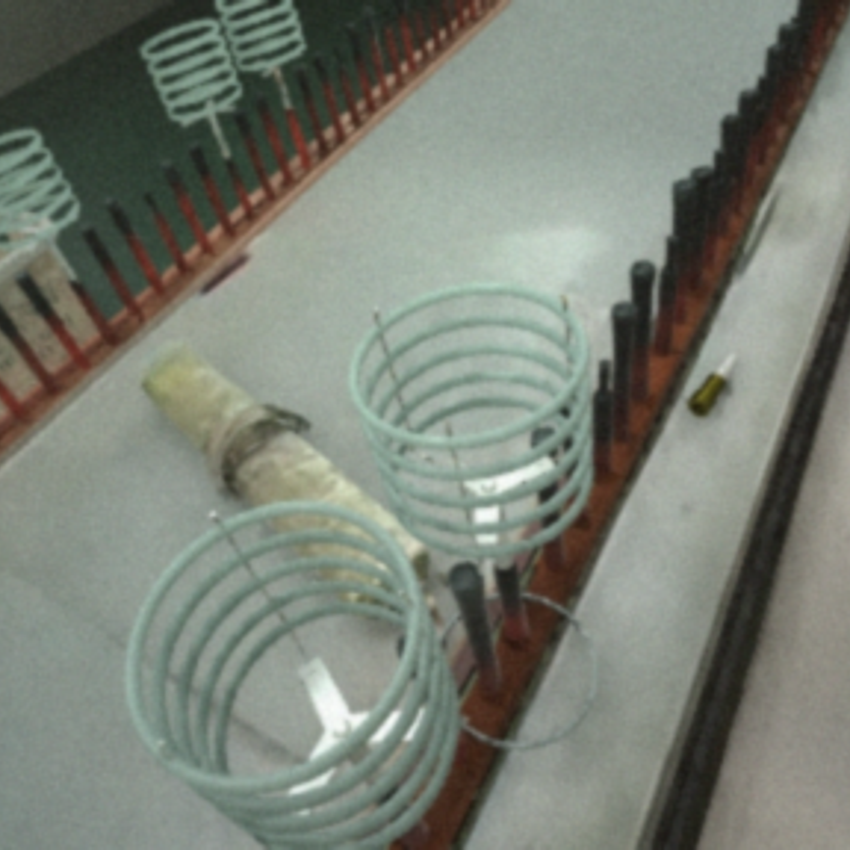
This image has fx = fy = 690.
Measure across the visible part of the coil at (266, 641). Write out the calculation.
Real size ≈ 13.6 cm
Endpoints: (170, 566), (444, 782)
Size in the image = sqrt((444 - 170)^2 + (782 - 566)^2) = 349 px
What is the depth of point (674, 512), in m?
0.569
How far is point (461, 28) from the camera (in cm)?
145.1
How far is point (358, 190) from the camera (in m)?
1.091
